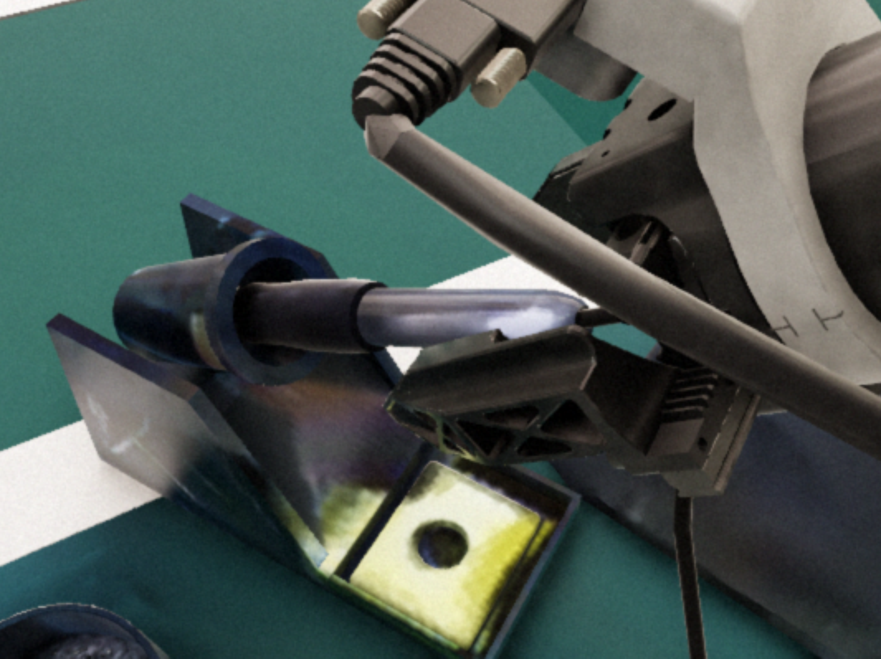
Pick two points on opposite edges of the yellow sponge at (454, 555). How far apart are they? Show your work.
Physical size ≈ 4.9 cm
Opposite edges: (390, 518), (505, 584)
Size in pixels = √((505 - 390)² + (584 - 518)²) = 133 px
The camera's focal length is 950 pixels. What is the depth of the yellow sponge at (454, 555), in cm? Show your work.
Distance from the camera = focal length · physical size / size in pixels = 950 · 4.9 / 133 = 35.0 cm
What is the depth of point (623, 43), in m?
0.134
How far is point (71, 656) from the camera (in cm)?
32.5
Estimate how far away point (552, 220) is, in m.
0.106
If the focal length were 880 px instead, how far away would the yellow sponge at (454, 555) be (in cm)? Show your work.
Distance from the camera = focal length · physical size / size in pixels = 880 · 4.9 / 133 = 32.4 cm
